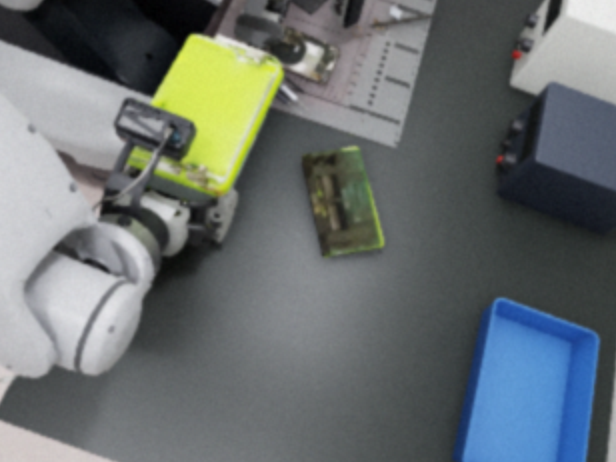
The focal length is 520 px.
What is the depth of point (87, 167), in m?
1.087
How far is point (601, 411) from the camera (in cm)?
62.3
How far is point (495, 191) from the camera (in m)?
0.712
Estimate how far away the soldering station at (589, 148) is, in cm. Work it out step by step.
Actual span: about 15.8 cm
Edge pixels: (563, 219), (607, 102)
Span in the image = sqrt((607 - 563)^2 + (219 - 102)^2) = 125 px
Distance from the camera = focal length * actual span / span in the image = 520 * 15.8 / 125 = 65.7 cm
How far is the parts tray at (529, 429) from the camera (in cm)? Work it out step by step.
Actual span: about 13.6 cm
Edge pixels: (466, 388), (590, 413)
Span in the image = sqrt((590 - 466)^2 + (413 - 388)^2) = 126 px
Distance from the camera = focal length * actual span / span in the image = 520 * 13.6 / 126 = 56.1 cm
